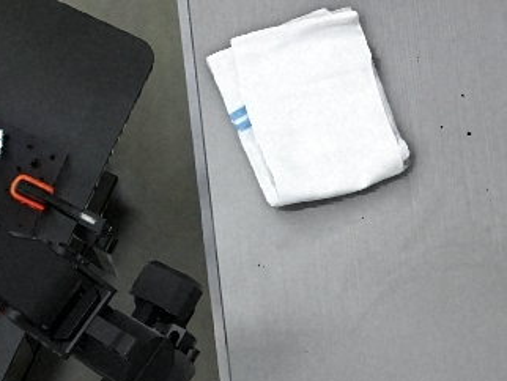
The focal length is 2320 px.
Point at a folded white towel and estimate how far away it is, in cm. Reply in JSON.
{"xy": [310, 81], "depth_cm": 241.8}
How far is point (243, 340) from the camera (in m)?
2.394
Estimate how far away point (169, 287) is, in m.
2.155
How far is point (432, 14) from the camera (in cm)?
245.4
